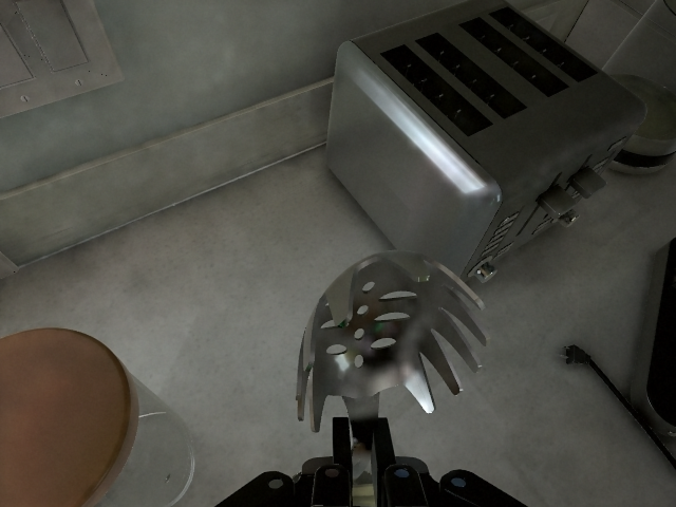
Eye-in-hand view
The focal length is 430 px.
Q: Which of the steel pasta server at [395, 372] or the glass electric kettle at [642, 170] is the shorter distance from the camera?
A: The steel pasta server.
Q: Please report the distance between the lens and the steel toaster at [499, 137]. [millimetres]
A: About 406mm.
Q: Please verify whether the lens is less than 1000mm from the spot at pixel [579, 265]. Answer yes or no.
A: Yes.
Q: does the spot at pixel [409, 273] sit further than 200mm away from the lens
Answer yes or no.
A: No.
Q: depth from camera for the spot at pixel [630, 247]
[millimetres]
A: About 601mm.
Q: nearer the camera? the spot at pixel [195, 121] or the spot at pixel [73, 452]
A: The spot at pixel [73, 452].
Q: How far away does the spot at pixel [312, 473] sit from the point where this was shot in millimetres?
A: About 154mm.
Q: dist the spot at pixel [409, 273] to the steel toaster at [499, 137] in millimetres?
A: About 348mm.
